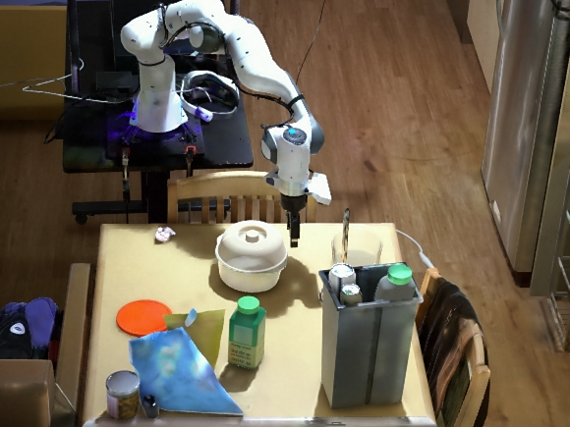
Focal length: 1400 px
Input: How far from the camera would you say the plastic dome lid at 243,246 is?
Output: 397cm
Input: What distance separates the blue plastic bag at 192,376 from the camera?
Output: 356cm
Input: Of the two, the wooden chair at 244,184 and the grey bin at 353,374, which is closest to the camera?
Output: the grey bin
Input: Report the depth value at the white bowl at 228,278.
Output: 403cm
